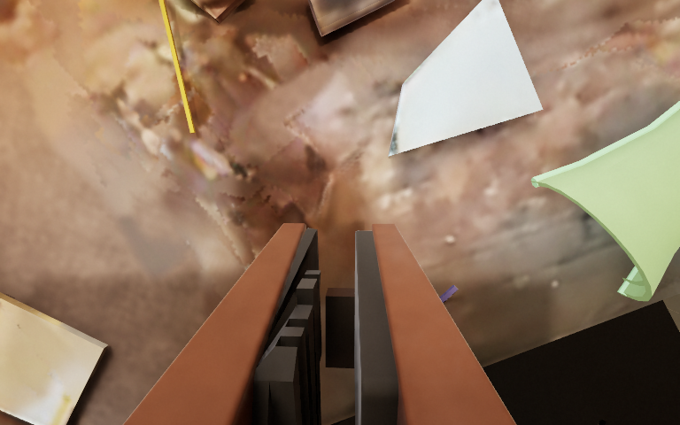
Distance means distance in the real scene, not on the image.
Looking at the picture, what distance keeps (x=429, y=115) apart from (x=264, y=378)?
78 millimetres

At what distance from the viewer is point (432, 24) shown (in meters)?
0.090

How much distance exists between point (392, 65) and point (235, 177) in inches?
2.10

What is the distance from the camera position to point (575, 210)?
9.5 cm

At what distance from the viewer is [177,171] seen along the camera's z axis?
0.096m

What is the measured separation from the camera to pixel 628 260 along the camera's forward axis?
0.097 m

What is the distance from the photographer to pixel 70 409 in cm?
10.2

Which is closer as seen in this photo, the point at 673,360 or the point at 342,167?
the point at 342,167

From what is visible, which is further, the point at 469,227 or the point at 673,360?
the point at 673,360

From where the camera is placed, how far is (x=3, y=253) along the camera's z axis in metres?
0.100

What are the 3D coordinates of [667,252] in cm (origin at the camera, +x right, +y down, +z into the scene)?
(7.9, 1.0, 8.1)

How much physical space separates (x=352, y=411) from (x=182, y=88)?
0.342ft

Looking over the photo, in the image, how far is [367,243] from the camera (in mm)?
54

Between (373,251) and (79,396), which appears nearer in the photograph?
(373,251)

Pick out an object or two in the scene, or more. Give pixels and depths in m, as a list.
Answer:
- pale green flared shell (650, 226): 0.079 m
- flat four-sided scrap (442, 96): 0.088 m

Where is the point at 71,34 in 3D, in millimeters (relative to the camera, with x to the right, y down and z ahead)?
(-73, -48, 92)

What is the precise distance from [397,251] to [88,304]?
0.101 metres

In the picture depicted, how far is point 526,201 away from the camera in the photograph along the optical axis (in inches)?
3.74
